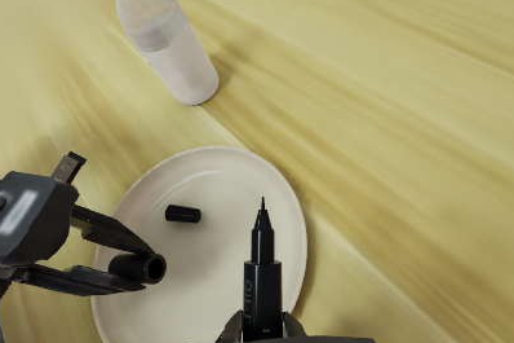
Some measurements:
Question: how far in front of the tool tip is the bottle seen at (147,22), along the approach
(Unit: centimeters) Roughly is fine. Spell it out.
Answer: Nineteen centimetres

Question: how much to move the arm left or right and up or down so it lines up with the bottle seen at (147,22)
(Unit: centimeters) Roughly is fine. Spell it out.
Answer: Left eleven centimetres / up fourteen centimetres

